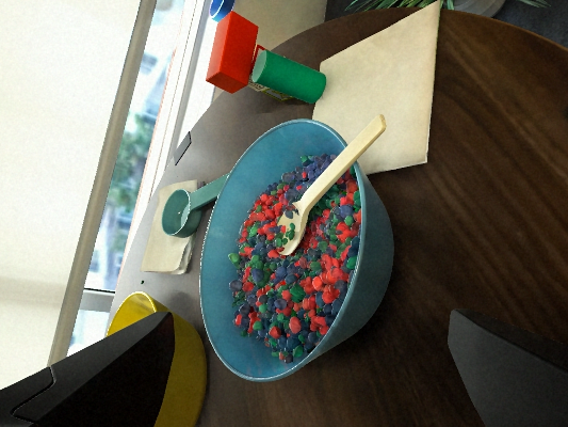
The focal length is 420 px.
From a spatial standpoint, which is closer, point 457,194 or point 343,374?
point 457,194

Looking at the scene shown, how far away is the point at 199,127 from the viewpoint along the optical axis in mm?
595

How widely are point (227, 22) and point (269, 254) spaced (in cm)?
20.9

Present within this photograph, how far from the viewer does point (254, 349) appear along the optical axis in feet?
0.989

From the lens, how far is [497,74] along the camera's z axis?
257mm

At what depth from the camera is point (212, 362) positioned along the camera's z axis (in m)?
0.424

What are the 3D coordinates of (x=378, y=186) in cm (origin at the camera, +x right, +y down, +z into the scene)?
(6.8, -2.0, 30.9)

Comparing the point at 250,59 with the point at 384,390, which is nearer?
the point at 384,390

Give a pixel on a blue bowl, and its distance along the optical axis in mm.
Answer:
(248,358), 291 mm

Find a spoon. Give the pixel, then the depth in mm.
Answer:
(343,162), 238 mm

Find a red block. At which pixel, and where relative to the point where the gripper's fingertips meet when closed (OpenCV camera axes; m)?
[234, 73], offset (-0.050, -0.152, 0.263)

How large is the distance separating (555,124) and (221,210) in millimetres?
239

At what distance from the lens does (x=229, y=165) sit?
0.497 m

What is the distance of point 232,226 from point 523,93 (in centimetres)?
22.7

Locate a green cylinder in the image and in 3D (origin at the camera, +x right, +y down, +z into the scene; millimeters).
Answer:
[290, 72], at (5, -121, 364)

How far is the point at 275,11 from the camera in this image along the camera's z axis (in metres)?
1.244

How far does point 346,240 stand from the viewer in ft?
0.826

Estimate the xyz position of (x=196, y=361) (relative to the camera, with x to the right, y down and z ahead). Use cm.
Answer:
(-8.5, 14.3, 40.8)

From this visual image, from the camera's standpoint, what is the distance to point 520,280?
21.9 cm

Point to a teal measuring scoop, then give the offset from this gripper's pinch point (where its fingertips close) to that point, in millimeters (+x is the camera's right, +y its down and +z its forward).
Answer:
(182, 220), offset (-137, -21, 435)

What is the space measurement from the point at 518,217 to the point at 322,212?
12.2 centimetres

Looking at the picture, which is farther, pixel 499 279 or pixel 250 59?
pixel 250 59
